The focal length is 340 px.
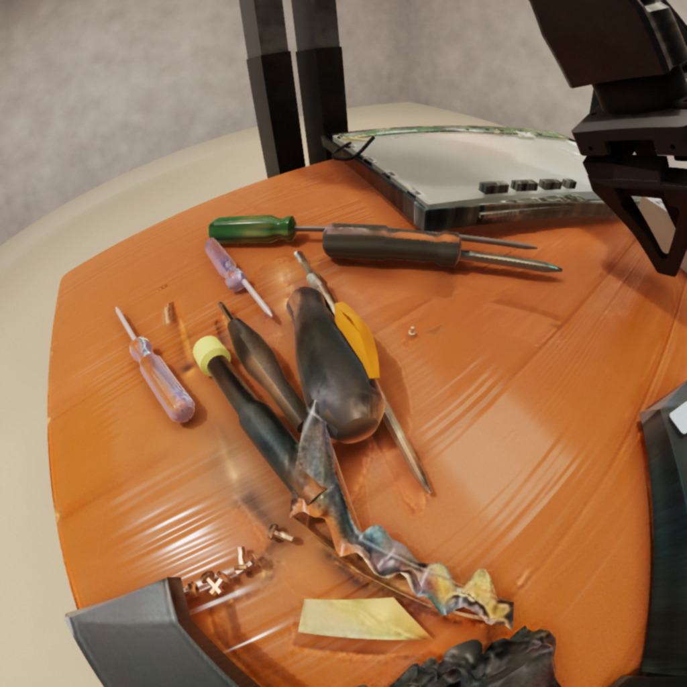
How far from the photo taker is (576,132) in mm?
114

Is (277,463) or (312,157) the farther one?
(312,157)

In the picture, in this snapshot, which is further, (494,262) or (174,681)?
(494,262)

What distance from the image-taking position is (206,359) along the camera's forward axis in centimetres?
13.4

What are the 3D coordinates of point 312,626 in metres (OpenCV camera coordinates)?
(-0.009, 0.081, 0.073)

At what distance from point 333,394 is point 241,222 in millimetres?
149

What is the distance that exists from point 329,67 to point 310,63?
3.6 cm

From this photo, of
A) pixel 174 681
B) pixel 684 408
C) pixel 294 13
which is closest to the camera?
pixel 174 681

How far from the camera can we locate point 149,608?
61 millimetres

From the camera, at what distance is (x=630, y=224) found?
0.439ft

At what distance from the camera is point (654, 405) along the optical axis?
0.313 ft

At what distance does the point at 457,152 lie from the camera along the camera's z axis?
27.3 cm

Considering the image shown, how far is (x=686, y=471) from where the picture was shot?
0.225ft

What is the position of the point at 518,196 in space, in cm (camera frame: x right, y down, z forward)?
(12.6, -10.6, 20.6)

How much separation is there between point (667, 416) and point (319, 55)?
0.621m

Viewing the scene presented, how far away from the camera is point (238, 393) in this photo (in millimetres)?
120

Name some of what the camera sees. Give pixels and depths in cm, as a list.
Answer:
- black handled screwdriver (386, 243): 17.1 cm
- long green handled screwdriver (268, 229): 19.8 cm
- orange black screwdriver (336, 343): 11.5 cm
- pale yellow tape strip (329, 621): 7.4 cm

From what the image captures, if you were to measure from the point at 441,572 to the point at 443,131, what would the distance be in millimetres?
418
